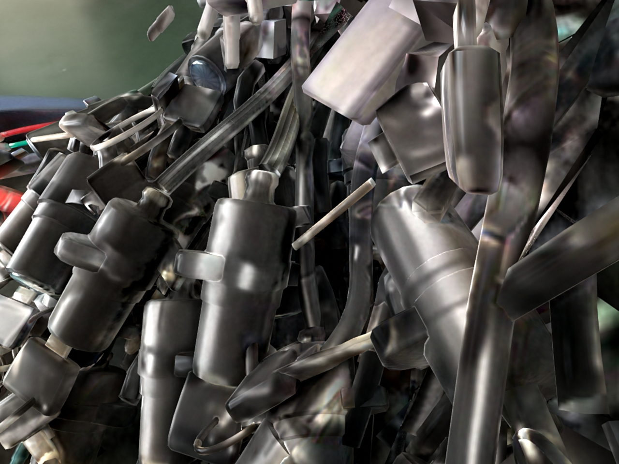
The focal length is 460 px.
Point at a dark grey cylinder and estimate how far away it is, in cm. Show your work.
Location: (229, 312)
Endpoints: (192, 368), (278, 176)
Size in pixels = sqrt((278 - 192)**2 + (368 - 176)**2) = 210 px
Real size ~ 6.1 cm
Distance from the camera = focal length * real size / size in pixels = 460 * 6.1 / 210 = 13.4 cm
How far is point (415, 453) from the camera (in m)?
0.119
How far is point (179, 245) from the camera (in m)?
0.149
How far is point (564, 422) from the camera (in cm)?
8.9
